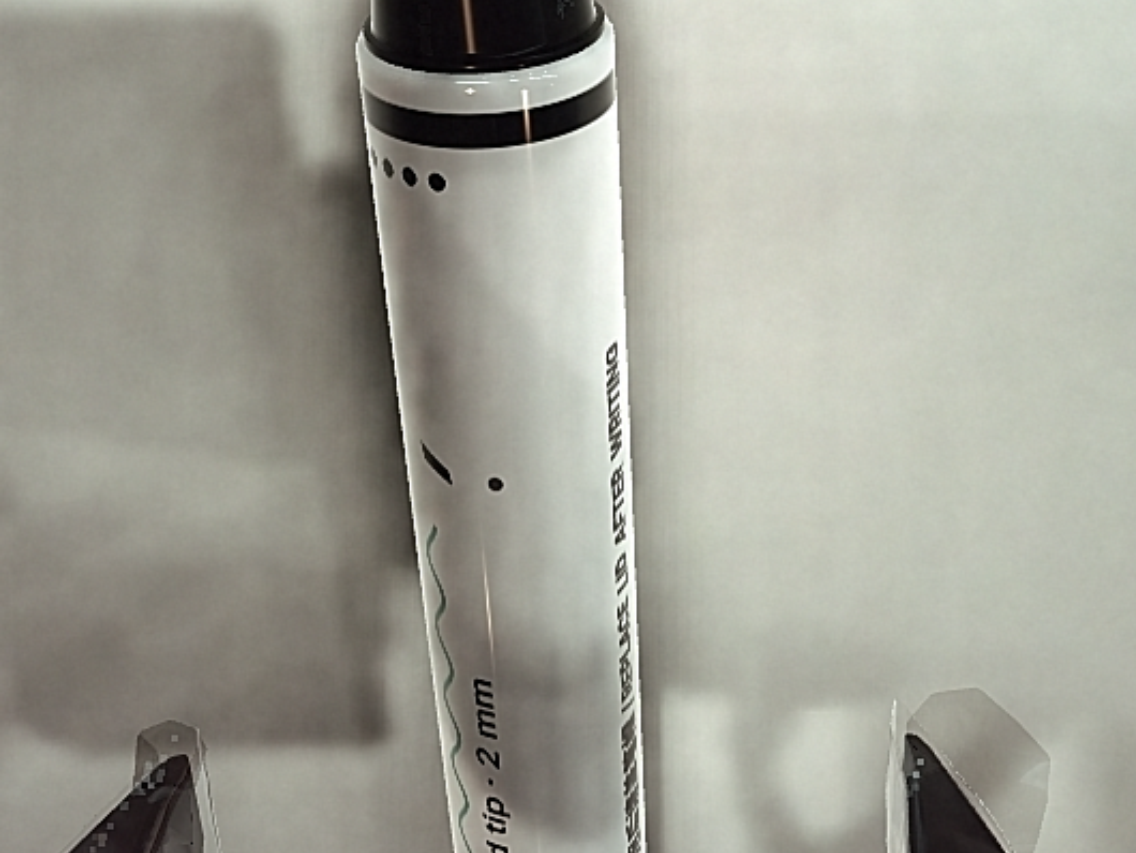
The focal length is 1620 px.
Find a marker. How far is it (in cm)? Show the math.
Position in the image: (551, 487)
Edges: (398, 406), (627, 397)
Apparent size = √((627 − 398)² + (406 − 397)²) = 229 px
True size ≈ 1.5 cm
Distance = focal length × true size ÷ apparent size = 1620 × 1.5 ÷ 229 = 10.6 cm
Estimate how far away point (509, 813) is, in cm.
11.6
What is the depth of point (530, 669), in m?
0.11
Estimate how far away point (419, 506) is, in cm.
10.8
